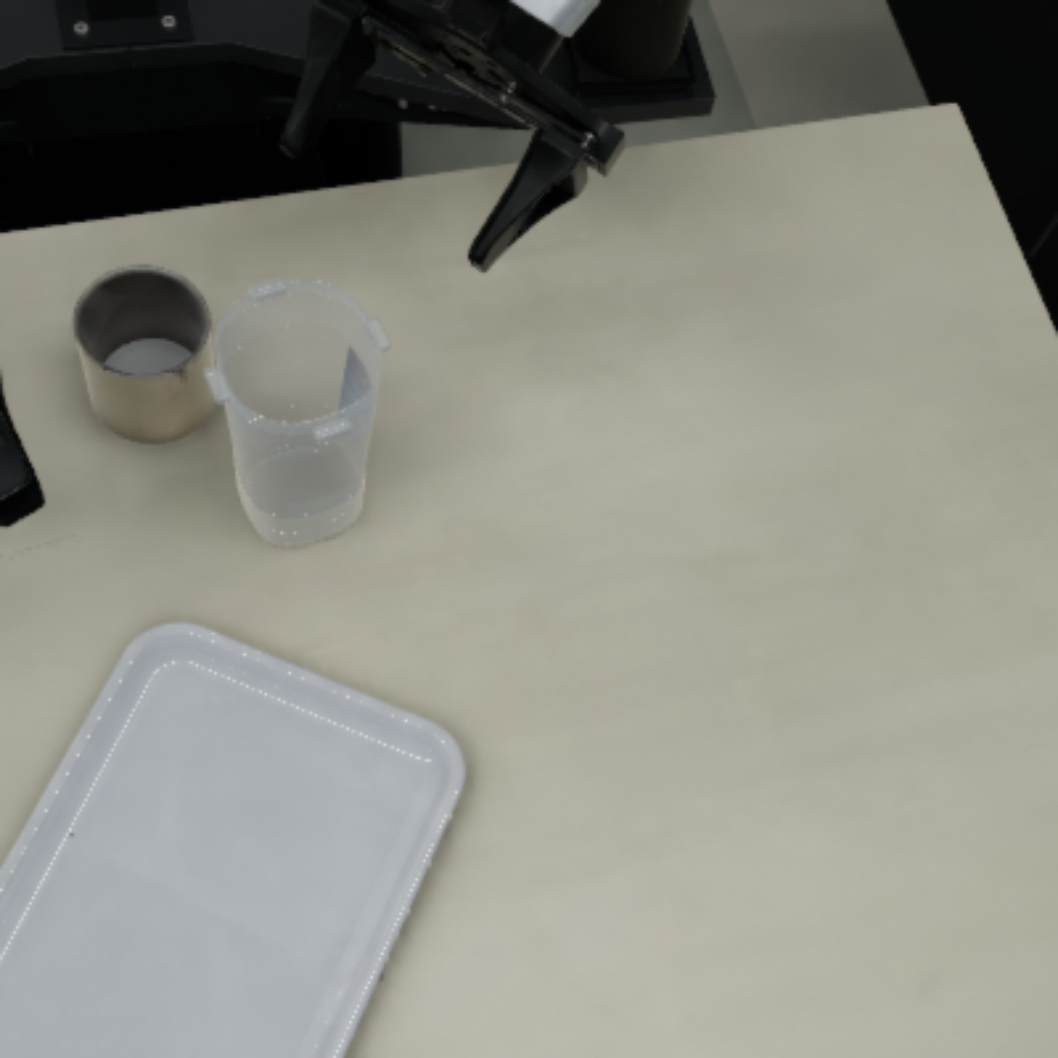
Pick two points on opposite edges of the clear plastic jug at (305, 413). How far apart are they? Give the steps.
Physical size ≈ 8.1 cm
Edges: (214, 397), (372, 425)
Size in the image = sqrt((372 - 214)^2 + (425 - 397)^2) = 160 px
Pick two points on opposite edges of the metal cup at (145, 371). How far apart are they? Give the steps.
Physical size ≈ 10.3 cm
Edges: (137, 264), (151, 444)
Size in the image = sqrt((151 - 137)^2 + (444 - 264)^2) = 181 px
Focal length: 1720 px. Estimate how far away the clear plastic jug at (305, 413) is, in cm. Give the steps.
Depth = focal length * physical size / size in the image = 1720 * 8.1 / 160 = 87.1 cm
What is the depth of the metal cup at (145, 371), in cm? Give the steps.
Depth = focal length * physical size / size in the image = 1720 * 10.3 / 181 = 97.9 cm
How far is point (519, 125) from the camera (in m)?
1.105
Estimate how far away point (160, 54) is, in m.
1.054
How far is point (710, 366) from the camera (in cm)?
109.2
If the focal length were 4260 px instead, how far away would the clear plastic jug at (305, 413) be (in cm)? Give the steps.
Depth = focal length * physical size / size in the image = 4260 * 8.1 / 160 = 215.7 cm
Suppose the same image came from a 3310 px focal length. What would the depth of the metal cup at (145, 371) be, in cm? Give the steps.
Depth = focal length * physical size / size in the image = 3310 * 10.3 / 181 = 188.4 cm
